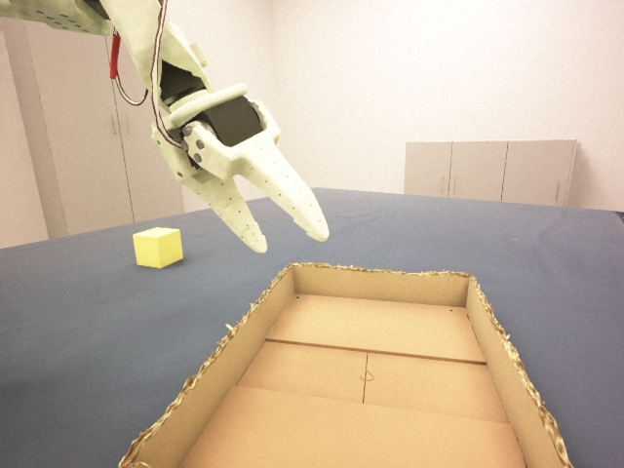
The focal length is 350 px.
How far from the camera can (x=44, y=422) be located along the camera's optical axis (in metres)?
0.20

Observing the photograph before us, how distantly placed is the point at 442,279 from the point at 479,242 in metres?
0.25

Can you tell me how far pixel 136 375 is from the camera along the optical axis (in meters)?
0.24

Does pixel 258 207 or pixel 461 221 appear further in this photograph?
pixel 258 207

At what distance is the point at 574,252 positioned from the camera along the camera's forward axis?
47.2 cm

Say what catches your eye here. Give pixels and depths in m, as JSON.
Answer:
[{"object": "yellow block", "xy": [160, 247], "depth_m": 0.441}]

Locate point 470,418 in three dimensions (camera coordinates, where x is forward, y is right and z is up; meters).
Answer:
(0.192, 0.086, -0.101)

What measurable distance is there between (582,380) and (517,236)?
0.37 metres

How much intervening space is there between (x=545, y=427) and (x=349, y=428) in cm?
8.8

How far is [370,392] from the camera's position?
214 mm

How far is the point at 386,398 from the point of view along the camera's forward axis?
209 mm

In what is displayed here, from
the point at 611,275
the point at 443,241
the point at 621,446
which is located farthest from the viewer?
the point at 443,241

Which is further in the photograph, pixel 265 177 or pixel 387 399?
pixel 387 399

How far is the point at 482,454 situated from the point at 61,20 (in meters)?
0.30

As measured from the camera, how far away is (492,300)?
0.34 m

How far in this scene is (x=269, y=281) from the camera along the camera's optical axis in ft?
1.30

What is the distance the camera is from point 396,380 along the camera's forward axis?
8.79 inches

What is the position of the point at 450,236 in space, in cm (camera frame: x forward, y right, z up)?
(55.9, 22.0, -0.4)
